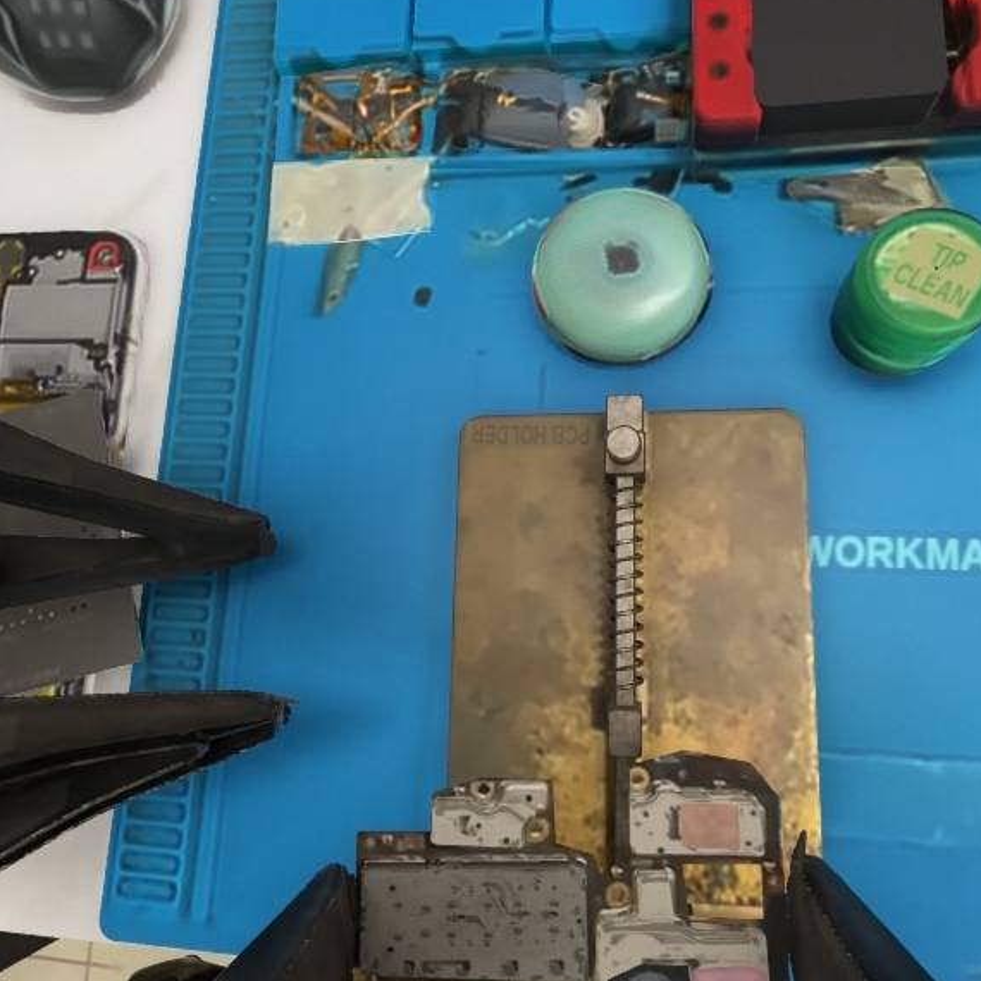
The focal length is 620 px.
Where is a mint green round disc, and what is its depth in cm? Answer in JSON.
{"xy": [627, 260], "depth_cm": 15.0}
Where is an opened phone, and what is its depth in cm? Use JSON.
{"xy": [86, 286], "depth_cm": 17.8}
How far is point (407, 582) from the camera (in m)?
0.158
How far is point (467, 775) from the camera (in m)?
0.146
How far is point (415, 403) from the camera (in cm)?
16.4
